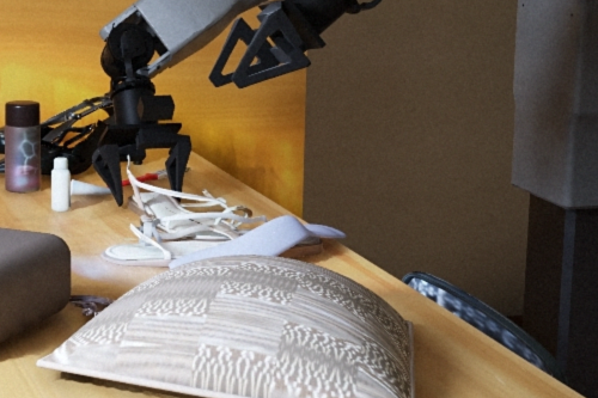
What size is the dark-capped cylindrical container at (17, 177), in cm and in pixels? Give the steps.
Actual span: about 9.2 cm
Opposite edges: (22, 126), (22, 193)
Apparent span = 193 - 126 = 67 px
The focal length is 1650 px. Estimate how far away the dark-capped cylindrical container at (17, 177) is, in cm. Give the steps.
Depth = focal length * actual span / apparent span = 1650 * 9.2 / 67 = 226.6 cm
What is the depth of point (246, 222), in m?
1.991
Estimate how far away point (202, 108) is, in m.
2.725
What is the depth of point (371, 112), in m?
4.058
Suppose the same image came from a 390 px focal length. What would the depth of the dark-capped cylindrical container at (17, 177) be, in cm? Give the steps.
Depth = focal length * actual span / apparent span = 390 * 9.2 / 67 = 53.6 cm
